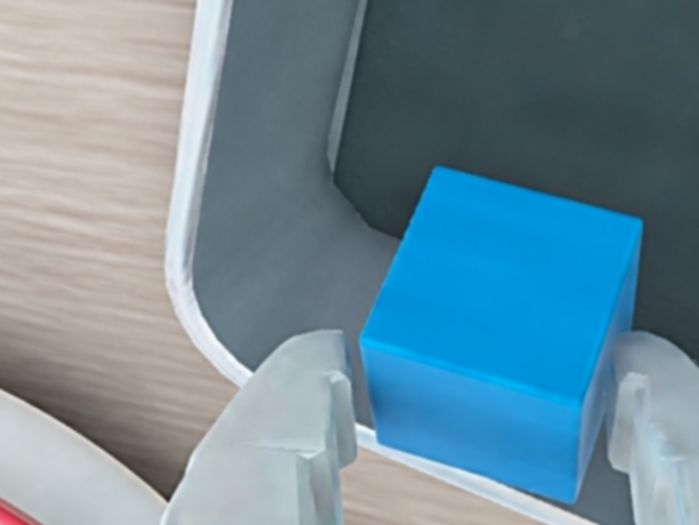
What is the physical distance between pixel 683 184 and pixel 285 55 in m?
0.046

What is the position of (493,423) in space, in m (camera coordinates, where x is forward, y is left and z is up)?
(0.136, -0.013, -0.014)

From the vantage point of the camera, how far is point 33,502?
0.212 m

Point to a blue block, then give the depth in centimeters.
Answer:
(473, 367), 13.0 centimeters

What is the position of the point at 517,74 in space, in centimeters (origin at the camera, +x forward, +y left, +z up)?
(16.6, -1.8, 2.1)

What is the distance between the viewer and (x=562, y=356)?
130 mm

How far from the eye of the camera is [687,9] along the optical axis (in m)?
0.153

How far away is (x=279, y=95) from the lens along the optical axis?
0.543 feet

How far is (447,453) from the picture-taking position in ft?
0.475

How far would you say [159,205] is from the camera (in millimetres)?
206

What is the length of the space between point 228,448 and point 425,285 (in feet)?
0.074

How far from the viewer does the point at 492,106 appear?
17.0 centimetres

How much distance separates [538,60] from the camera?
0.538 feet

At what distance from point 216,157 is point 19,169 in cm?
5.9
